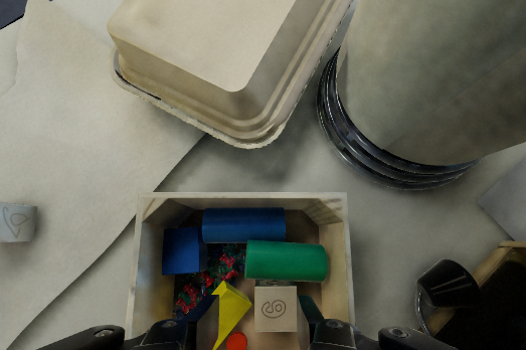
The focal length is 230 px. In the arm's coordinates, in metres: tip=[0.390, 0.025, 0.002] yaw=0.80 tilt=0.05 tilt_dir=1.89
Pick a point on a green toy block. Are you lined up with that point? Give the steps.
Green toy block: at (307, 258)
Going straight down, the gripper lands at: (258, 294)
Offset right in the image: about 0.034 m
Offset up in the image: about 0.025 m
Image right, in the arm's axes = (cos(yaw), sin(yaw)) = (cos(0.80), sin(0.80)) = (0.697, 0.717)
Image up, in the arm's axes = (-sin(yaw), cos(yaw)) = (-0.717, 0.697)
Move = offset right * image right + offset up * image up = 0.034 * (0.697, 0.717) + 0.025 * (-0.717, 0.697) = (0.006, 0.042) m
Target = tip + move = (0.390, 0.025) + (0.006, 0.042) = (0.396, 0.067) m
Distance to move = sqrt(0.006^2 + 0.042^2) = 0.042 m
Lined up (within 0.02 m)? 0.042 >= 0.02, so no
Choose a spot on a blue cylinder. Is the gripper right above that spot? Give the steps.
Blue cylinder: at (240, 220)
Going straight down, the gripper lands at: (258, 294)
Offset right in the image: about -0.013 m
Offset up in the image: about 0.051 m
Image right, in the arm's axes = (cos(yaw), sin(yaw)) = (cos(0.80), sin(0.80)) = (0.697, 0.717)
Image up, in the arm's axes = (-sin(yaw), cos(yaw)) = (-0.717, 0.697)
Move = offset right * image right + offset up * image up = -0.013 * (0.697, 0.717) + 0.051 * (-0.717, 0.697) = (-0.046, 0.026) m
Target = tip + move = (0.390, 0.025) + (-0.046, 0.026) = (0.344, 0.051) m
Distance to move = sqrt((-0.046)^2 + 0.026^2) = 0.053 m
Lined up (within 0.02 m)? 0.053 >= 0.02, so no
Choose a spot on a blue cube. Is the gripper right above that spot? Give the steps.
Blue cube: at (181, 241)
Going straight down, the gripper lands at: (258, 294)
Offset right in the image: about -0.056 m
Offset up in the image: about 0.036 m
Image right, in the arm's axes = (cos(yaw), sin(yaw)) = (cos(0.80), sin(0.80)) = (0.697, 0.717)
Image up, in the arm's axes = (-sin(yaw), cos(yaw)) = (-0.717, 0.697)
Move = offset right * image right + offset up * image up = -0.056 * (0.697, 0.717) + 0.036 * (-0.717, 0.697) = (-0.065, -0.015) m
Target = tip + move = (0.390, 0.025) + (-0.065, -0.015) = (0.325, 0.010) m
Distance to move = sqrt((-0.065)^2 + (-0.015)^2) = 0.067 m
Lined up (within 0.02 m)? 0.067 >= 0.02, so no
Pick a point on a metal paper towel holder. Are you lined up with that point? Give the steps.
Metal paper towel holder: at (448, 173)
Going straight down, the gripper lands at: (258, 294)
Offset right in the image: about 0.159 m
Offset up in the image: about 0.093 m
Image right, in the arm's axes = (cos(yaw), sin(yaw)) = (cos(0.80), sin(0.80)) = (0.697, 0.717)
Image up, in the arm's axes = (-sin(yaw), cos(yaw)) = (-0.717, 0.697)
Move = offset right * image right + offset up * image up = 0.159 * (0.697, 0.717) + 0.093 * (-0.717, 0.697) = (0.044, 0.179) m
Target = tip + move = (0.390, 0.025) + (0.044, 0.179) = (0.434, 0.204) m
Distance to move = sqrt(0.044^2 + 0.179^2) = 0.184 m
Lined up (within 0.02 m)? 0.184 >= 0.02, so no
